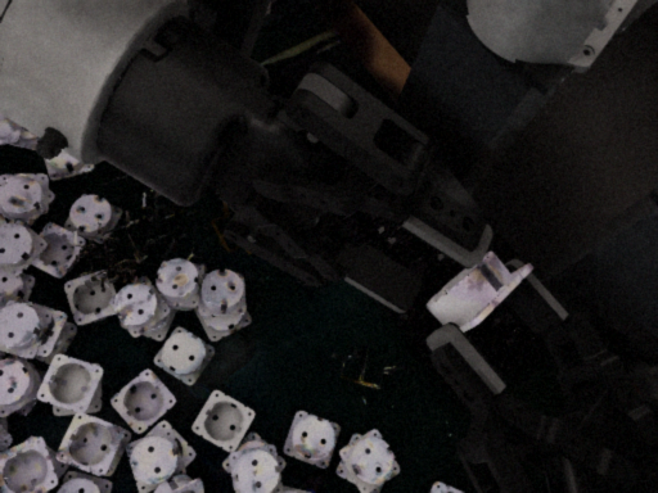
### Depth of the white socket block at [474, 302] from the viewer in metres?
0.303 metres

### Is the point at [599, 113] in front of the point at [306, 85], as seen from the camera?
No

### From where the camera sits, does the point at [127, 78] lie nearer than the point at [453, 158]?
Yes

